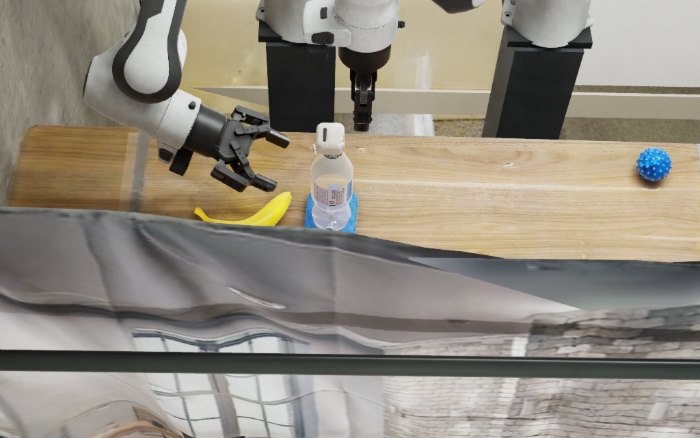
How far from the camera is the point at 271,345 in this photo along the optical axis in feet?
3.520

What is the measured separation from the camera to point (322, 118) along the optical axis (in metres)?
2.306

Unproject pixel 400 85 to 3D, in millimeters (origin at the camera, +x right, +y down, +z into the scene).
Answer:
(148, -391, 3119)

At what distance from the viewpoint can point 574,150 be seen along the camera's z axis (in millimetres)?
1988

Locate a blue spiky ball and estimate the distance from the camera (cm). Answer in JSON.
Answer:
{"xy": [655, 170], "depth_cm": 190.9}

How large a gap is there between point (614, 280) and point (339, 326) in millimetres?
265

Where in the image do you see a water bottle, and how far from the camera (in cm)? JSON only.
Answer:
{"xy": [327, 213], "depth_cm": 179.3}

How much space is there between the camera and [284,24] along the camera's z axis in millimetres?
2096

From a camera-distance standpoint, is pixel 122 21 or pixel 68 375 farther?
pixel 122 21

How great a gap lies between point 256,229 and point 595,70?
2.527 metres

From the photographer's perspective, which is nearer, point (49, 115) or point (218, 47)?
point (49, 115)

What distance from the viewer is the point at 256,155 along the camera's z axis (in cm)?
196.0

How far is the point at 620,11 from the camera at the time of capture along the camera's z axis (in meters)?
3.010

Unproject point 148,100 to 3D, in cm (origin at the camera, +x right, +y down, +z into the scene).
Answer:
(-29.6, -17.4, 156.2)

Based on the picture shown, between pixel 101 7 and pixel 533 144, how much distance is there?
1.157m

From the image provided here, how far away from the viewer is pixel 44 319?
1020 millimetres

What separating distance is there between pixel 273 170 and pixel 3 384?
88.0 cm

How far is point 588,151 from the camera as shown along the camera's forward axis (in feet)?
6.521

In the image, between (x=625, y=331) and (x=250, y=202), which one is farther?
(x=250, y=202)
